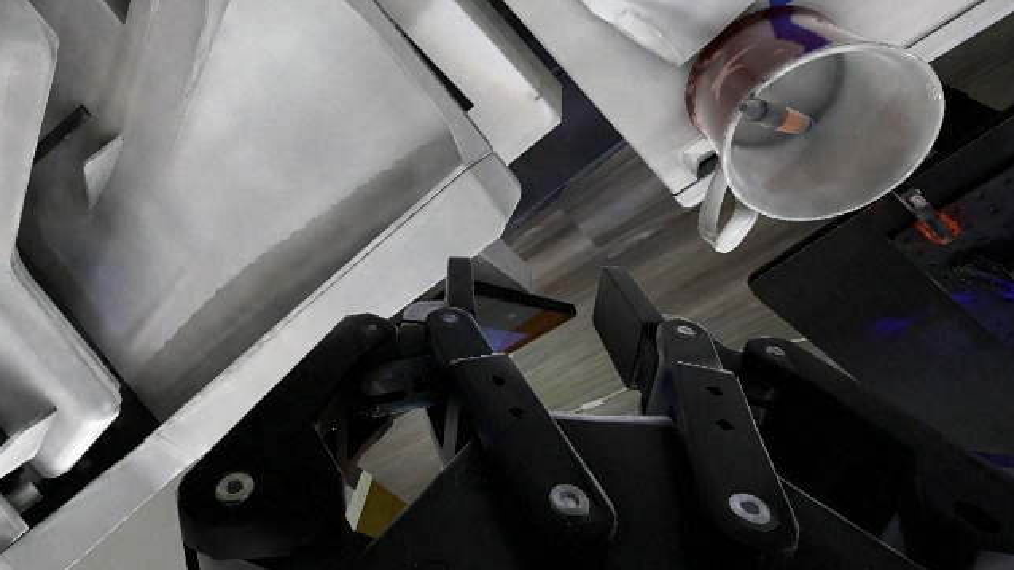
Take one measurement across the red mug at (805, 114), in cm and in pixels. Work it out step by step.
Real size ≈ 12.6 cm
Opposite edges: (769, 6), (839, 214)
Size in pixels = √((839 − 769)² + (214 − 6)²) = 219 px
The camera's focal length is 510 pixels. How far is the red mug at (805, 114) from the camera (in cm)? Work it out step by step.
Depth = focal length × real size ÷ size in pixels = 510 × 12.6 ÷ 219 = 29.3 cm
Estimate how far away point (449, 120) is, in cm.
21.0
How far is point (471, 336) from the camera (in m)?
0.115
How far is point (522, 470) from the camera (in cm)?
7.5
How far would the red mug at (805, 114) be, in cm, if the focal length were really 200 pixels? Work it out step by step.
Depth = focal length × real size ÷ size in pixels = 200 × 12.6 ÷ 219 = 11.5 cm
